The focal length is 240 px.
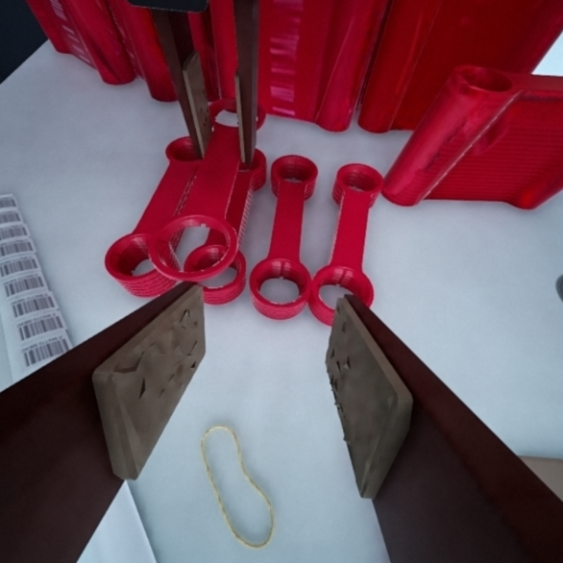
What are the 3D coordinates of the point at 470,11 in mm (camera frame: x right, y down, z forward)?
(151, -211, 231)

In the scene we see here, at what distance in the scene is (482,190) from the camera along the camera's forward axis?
0.227m

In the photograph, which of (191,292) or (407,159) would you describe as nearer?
(191,292)

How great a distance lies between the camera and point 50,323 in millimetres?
138

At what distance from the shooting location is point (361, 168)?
0.733 ft

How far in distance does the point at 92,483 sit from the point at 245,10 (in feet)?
0.487

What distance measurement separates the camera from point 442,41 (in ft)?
0.802

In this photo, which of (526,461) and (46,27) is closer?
(526,461)

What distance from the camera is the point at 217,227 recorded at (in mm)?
121

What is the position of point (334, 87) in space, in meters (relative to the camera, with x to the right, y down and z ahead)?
(0.049, -0.176, 0.258)

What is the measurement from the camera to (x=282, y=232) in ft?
0.568

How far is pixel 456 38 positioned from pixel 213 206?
0.276 m

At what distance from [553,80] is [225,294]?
0.824ft

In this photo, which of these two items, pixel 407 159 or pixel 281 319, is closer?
pixel 281 319

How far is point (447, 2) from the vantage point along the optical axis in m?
0.227

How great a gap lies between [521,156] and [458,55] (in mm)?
119

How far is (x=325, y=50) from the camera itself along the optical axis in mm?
248
